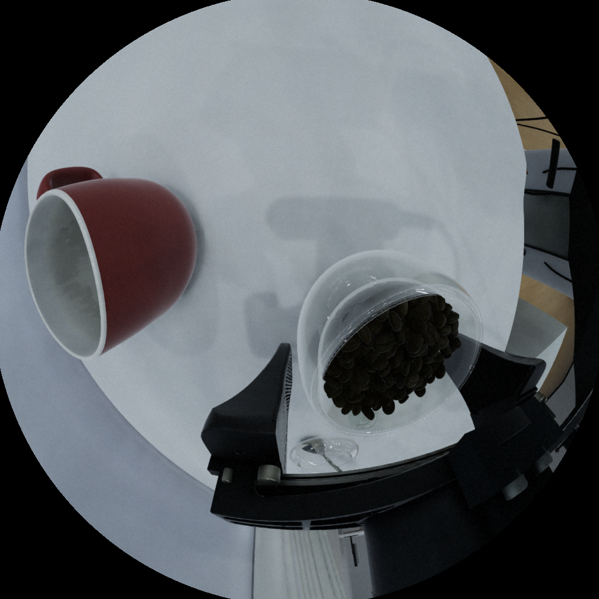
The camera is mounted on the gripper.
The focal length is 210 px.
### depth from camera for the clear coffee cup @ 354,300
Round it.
The depth is 3 inches.

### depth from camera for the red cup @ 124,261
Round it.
The depth is 2 inches.

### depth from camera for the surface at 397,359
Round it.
The depth is 4 inches.

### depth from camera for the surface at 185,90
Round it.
The depth is 3 inches.

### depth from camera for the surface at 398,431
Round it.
The depth is 9 inches.

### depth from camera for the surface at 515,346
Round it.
The depth is 20 inches.

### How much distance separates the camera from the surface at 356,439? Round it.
9 inches from the camera.

